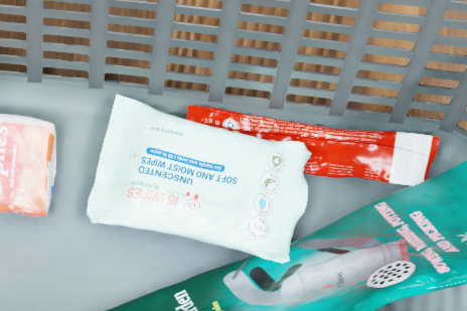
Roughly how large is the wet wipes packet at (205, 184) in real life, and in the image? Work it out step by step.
True span ~ 12.4 cm
Opposite edges: (99, 157), (304, 210)
Apparent span = sqrt((304 - 99)**2 + (210 - 157)**2) = 212 px
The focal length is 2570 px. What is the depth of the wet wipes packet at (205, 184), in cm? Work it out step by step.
Distance from the camera = focal length * true span / apparent span = 2570 * 12.4 / 212 = 150.3 cm
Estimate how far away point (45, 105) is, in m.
1.53
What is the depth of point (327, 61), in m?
1.46
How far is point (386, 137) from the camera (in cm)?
151.7
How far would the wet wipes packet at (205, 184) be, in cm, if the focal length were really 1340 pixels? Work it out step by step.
Distance from the camera = focal length * true span / apparent span = 1340 * 12.4 / 212 = 78.4 cm
